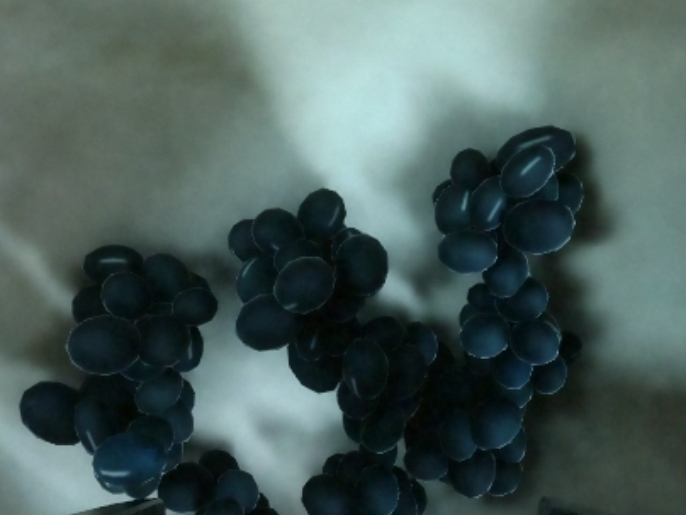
Operator: How far from the camera would you say the point at (99, 242) is in inches?
Robot: Approx. 5.2 inches
Operator: What's the range from the camera to the point at (102, 94) in inches?
Robot: Approx. 4.8 inches
Operator: Can you tell if the point at (605, 468) is more than 4 inches away from the camera?
Robot: Yes
Operator: distance camera the point at (403, 41)
(Unit: inches)
Robot: Approx. 4.7 inches
Operator: What is the distance between the camera and the point at (411, 369) in inches?
Robot: Approx. 4.9 inches
Operator: i need the depth for the point at (298, 250)
(Unit: inches)
Robot: Approx. 4.6 inches
Operator: How much distance separates the camera from the point at (140, 306) in inches?
Robot: Approx. 4.7 inches
